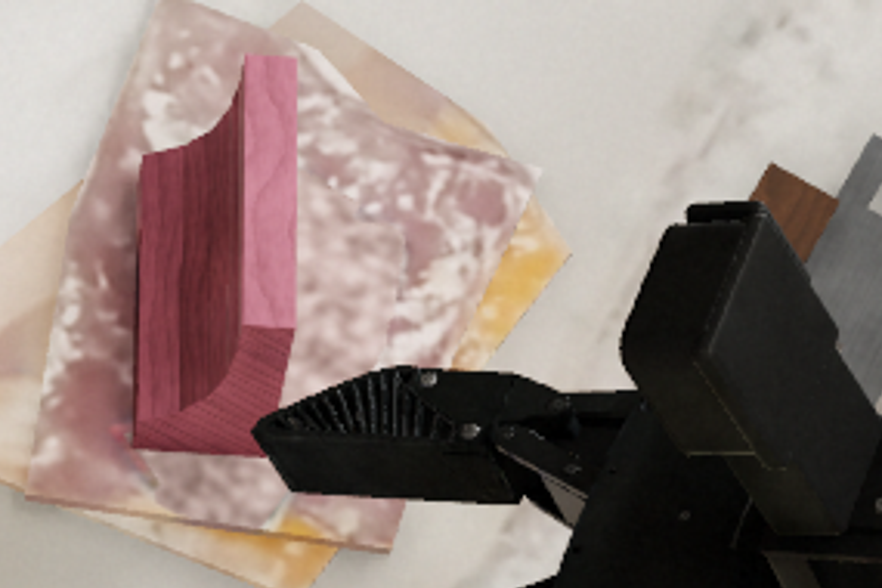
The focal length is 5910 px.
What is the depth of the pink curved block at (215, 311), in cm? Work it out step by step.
Physical size ≈ 9.7 cm
Edge pixels: (215, 123), (215, 454)
Size in the image = 454 - 123 = 331 px
Depth = focal length * physical size / size in the image = 5910 * 9.7 / 331 = 173.2 cm
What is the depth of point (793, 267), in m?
1.365
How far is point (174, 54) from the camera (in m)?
1.753
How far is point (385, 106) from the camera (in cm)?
176.2
